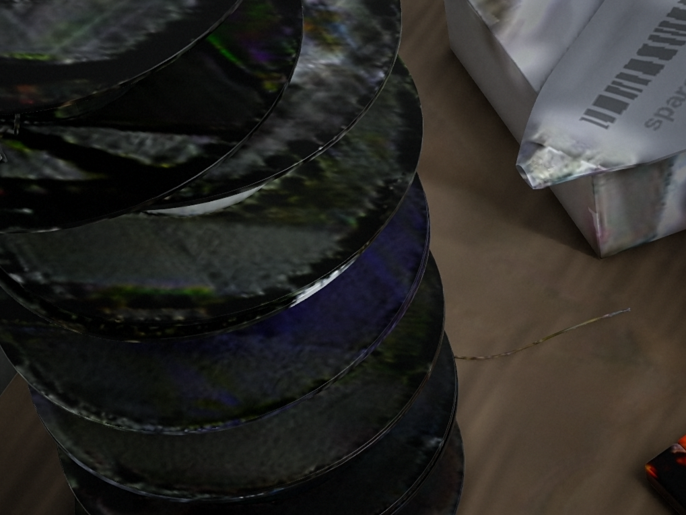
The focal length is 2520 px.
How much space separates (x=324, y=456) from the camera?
3.759 feet

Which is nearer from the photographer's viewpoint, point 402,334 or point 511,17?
point 402,334

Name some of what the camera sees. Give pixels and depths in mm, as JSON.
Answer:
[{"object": "filament spool", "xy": [100, 358], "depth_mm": 1111}]

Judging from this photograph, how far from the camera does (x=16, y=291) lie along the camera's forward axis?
1.06 metres

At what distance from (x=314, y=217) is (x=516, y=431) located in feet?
0.97

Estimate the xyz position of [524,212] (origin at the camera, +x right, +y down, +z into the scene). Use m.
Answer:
(0.102, -0.025, 1.407)

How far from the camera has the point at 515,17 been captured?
140.3 centimetres

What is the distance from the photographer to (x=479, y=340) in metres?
1.35

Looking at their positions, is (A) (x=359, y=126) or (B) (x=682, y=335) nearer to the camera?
(A) (x=359, y=126)

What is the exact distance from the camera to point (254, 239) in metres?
1.05

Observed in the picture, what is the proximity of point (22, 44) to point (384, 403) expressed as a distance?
0.29 meters

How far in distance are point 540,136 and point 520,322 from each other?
10.5 centimetres

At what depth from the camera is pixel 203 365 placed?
1.10 m

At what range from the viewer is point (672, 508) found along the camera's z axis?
126.8 centimetres

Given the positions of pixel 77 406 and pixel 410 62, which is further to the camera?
pixel 410 62

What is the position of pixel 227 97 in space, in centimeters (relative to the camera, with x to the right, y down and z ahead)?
(-4.6, -6.4, 101.2)

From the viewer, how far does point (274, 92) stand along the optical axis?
1010 mm

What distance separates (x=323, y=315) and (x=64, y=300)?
126 mm
